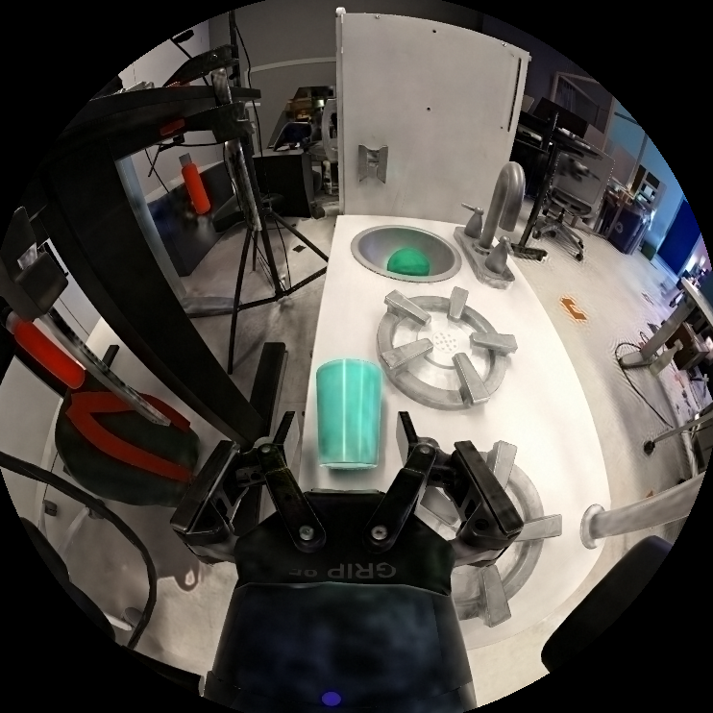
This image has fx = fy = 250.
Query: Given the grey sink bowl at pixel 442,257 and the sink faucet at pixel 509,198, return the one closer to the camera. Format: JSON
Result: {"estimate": "sink faucet"}
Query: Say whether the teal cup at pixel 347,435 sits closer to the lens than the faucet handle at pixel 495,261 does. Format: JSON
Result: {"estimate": true}
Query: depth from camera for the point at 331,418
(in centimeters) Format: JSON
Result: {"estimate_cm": 15.5}
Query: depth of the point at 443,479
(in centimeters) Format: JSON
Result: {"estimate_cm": 11.8}
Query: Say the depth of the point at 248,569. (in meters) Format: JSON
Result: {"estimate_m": 0.060}
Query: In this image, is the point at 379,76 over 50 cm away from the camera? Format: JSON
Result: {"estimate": false}
